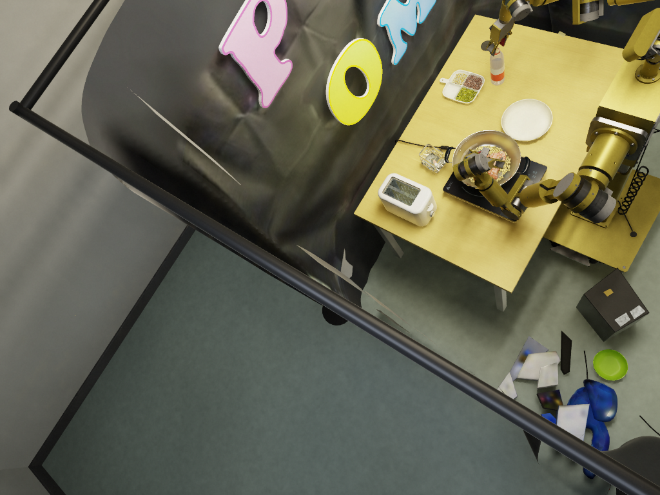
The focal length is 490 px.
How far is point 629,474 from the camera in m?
0.495

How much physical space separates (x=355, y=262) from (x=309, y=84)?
47.25 inches

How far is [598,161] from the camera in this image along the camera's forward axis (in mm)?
1491

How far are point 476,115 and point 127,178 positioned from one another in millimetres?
1820

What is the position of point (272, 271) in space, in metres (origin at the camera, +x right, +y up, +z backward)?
(-0.085, -0.034, -0.711)

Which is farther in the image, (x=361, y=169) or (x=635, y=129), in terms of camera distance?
(x=361, y=169)

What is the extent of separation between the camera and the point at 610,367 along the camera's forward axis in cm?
239.8

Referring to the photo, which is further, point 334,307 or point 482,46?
point 482,46

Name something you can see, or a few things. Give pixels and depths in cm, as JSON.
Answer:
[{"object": "white divided dish", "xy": [454, 91], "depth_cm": 234.6}, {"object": "silver wire utensil basket", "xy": [430, 167], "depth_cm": 220.5}, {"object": "white toaster", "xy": [414, 197], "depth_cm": 207.5}, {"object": "white round plate", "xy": [523, 116], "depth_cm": 218.5}, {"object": "silver steel pan", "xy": [457, 155], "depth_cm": 212.1}, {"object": "clear water bottle", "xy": [495, 74], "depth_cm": 220.1}]

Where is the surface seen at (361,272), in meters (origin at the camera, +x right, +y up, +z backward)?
(0.182, -0.149, -2.832)

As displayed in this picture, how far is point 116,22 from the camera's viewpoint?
107.6cm

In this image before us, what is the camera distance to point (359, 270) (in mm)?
2803

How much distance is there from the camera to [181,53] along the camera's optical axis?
1251mm

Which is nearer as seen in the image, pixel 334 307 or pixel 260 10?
pixel 334 307

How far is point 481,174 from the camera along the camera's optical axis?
171.5 centimetres

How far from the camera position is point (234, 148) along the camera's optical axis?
156.0 cm

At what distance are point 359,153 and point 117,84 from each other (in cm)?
129.5

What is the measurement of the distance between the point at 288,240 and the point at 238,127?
1.955 feet
